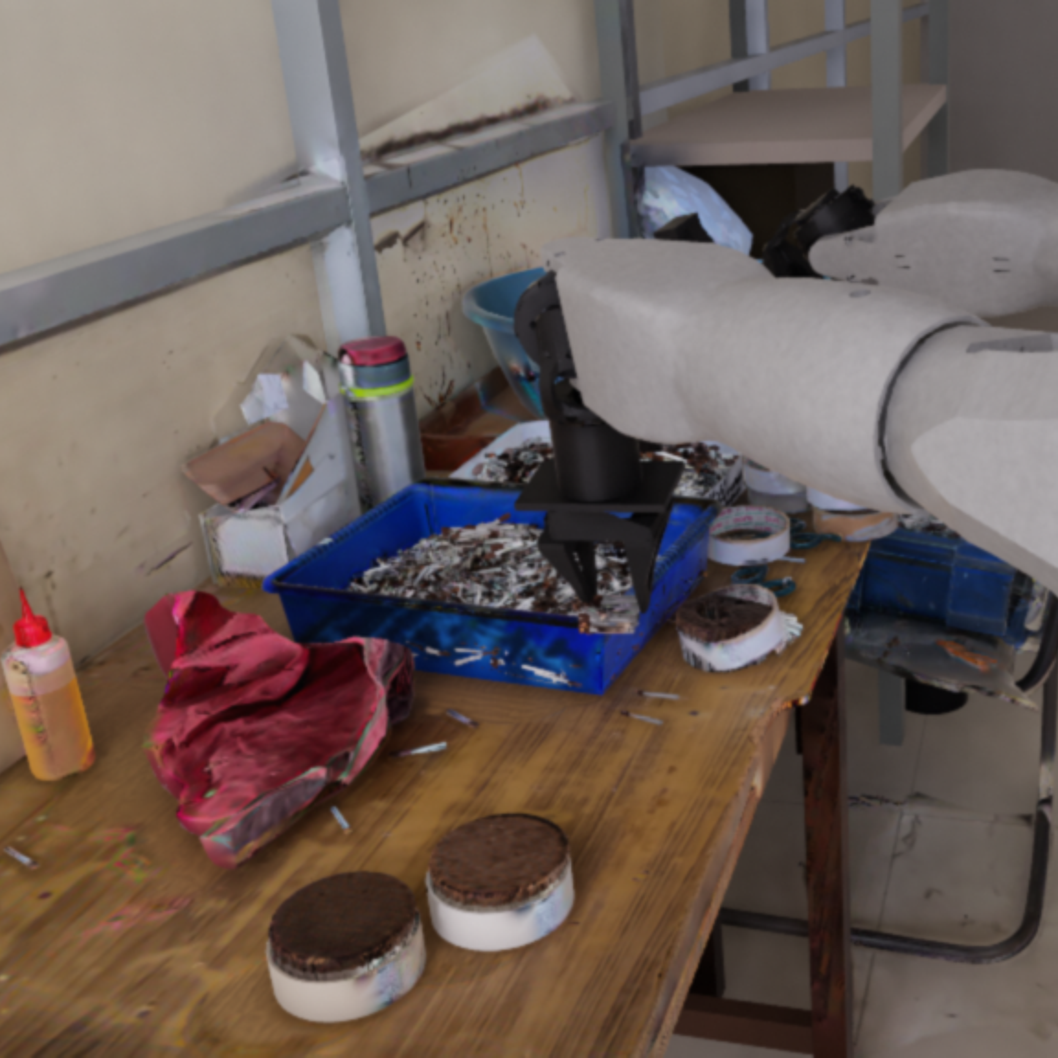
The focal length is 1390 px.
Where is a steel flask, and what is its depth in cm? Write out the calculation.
Location: (395, 441)
Edges: (347, 428), (416, 416)
Apparent span = √((416 − 347)² + (428 − 416)²) = 70 px
Actual span ≈ 6.5 cm
Depth = focal length × actual span ÷ apparent span = 1390 × 6.5 ÷ 70 = 129.1 cm
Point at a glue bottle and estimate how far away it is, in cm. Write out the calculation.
Location: (63, 728)
Edges: (22, 608), (68, 776)
Apparent span = √((68 − 22)² + (776 − 608)²) = 174 px
Actual span ≈ 12.6 cm
Depth = focal length × actual span ÷ apparent span = 1390 × 12.6 ÷ 174 = 100.7 cm
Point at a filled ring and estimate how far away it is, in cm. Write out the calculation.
Location: (531, 895)
Edges: (426, 888), (570, 875)
Apparent span = √((570 − 426)² + (888 − 875)²) = 145 px
Actual span ≈ 8.4 cm
Depth = focal length × actual span ÷ apparent span = 1390 × 8.4 ÷ 145 = 80.5 cm
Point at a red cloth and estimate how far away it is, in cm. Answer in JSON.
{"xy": [274, 759], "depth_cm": 93.3}
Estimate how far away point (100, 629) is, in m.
1.188
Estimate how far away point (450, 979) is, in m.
0.772
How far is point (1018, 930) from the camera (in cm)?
197.2
